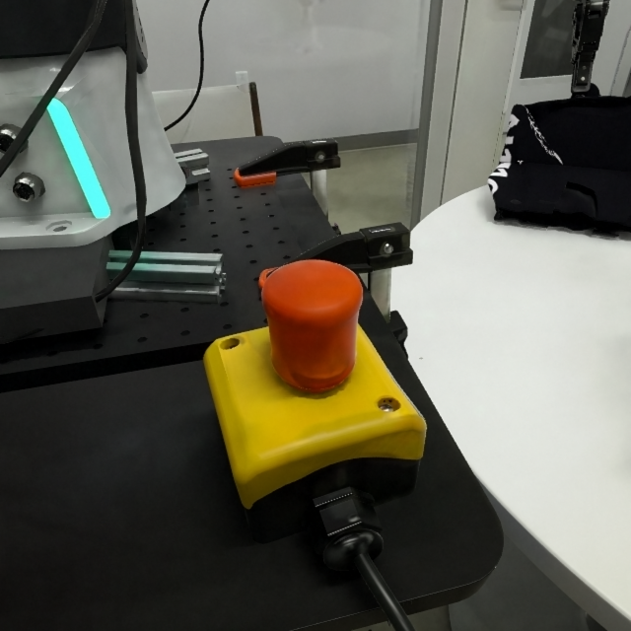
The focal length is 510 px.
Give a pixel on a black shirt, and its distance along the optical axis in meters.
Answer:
(537,185), 0.694 meters

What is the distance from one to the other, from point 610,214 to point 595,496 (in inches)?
16.71

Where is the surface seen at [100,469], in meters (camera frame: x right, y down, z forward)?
(-0.103, 0.074, 0.243)

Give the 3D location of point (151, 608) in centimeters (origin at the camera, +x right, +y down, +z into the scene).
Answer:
(-6.2, 11.0, 19.1)

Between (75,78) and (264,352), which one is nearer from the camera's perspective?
(264,352)

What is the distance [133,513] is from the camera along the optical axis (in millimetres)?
223

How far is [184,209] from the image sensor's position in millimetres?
457

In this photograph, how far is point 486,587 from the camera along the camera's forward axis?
3.238 ft

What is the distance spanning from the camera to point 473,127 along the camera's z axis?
4.892ft

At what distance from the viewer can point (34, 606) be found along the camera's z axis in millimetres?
192

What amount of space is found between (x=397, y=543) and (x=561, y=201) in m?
0.599

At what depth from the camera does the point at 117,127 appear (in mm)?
332

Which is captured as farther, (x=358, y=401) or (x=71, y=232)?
(x=71, y=232)

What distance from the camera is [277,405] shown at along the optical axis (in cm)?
19.3

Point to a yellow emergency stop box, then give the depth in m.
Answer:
(327, 479), 0.197 m

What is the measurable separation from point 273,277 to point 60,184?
21.6 centimetres

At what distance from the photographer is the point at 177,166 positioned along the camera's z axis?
0.398 m

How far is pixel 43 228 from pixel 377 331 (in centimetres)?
22.6
